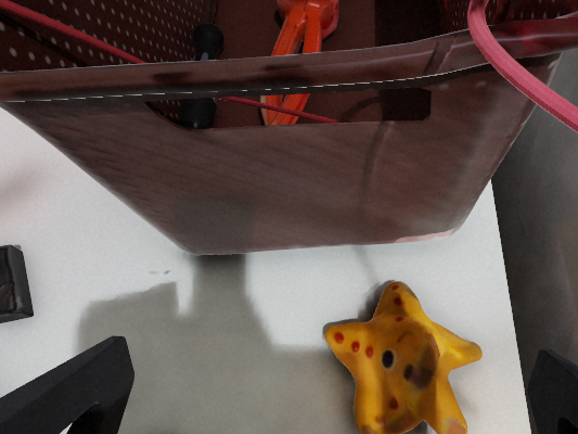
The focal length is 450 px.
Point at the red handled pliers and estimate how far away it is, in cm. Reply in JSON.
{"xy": [320, 14], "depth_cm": 27.3}
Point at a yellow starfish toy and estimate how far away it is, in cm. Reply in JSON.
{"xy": [386, 355], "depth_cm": 19.2}
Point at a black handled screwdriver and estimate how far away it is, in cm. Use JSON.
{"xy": [207, 50], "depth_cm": 27.6}
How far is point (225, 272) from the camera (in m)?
0.235
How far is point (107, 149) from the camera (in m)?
0.140
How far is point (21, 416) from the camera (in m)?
0.072
